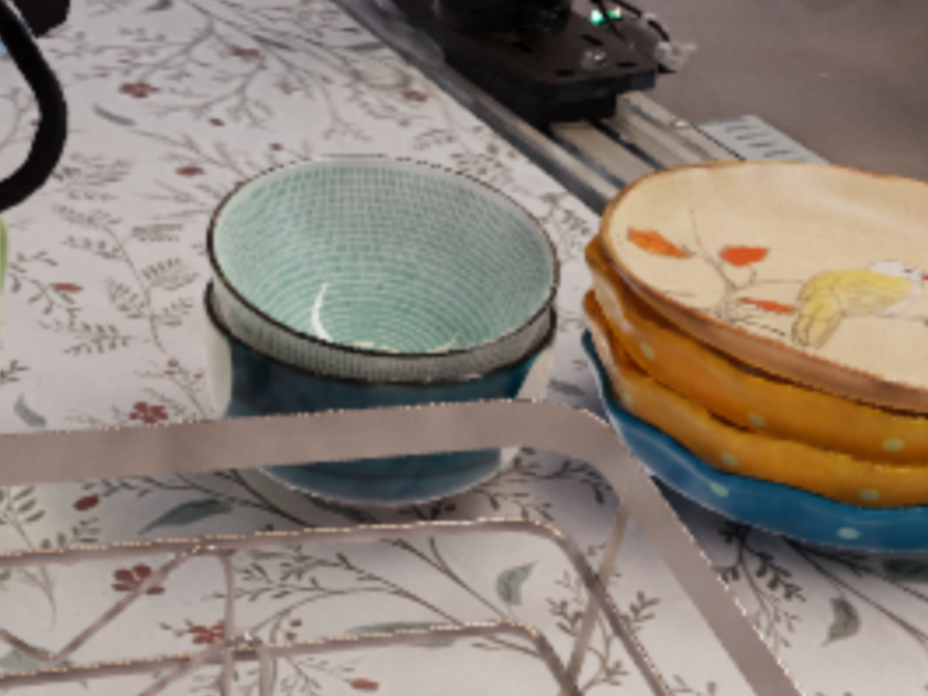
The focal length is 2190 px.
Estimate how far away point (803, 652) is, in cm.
68.1
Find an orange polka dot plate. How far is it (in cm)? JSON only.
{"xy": [803, 459], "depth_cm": 71.3}
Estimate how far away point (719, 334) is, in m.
0.709
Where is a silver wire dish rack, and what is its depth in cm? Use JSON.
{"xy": [246, 452], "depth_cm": 53.7}
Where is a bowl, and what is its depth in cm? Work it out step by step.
Pixel: (292, 250)
Edge pixels: (210, 267), (560, 267)
Size in pixels = 560 − 210 = 350 px
Actual size ≈ 11.2 cm
Distance = focal length × actual size / size in pixels = 2190 × 11.2 / 350 = 70.1 cm
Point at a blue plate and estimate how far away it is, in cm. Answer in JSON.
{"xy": [796, 522], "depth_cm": 72.8}
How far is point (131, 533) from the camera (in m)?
0.688
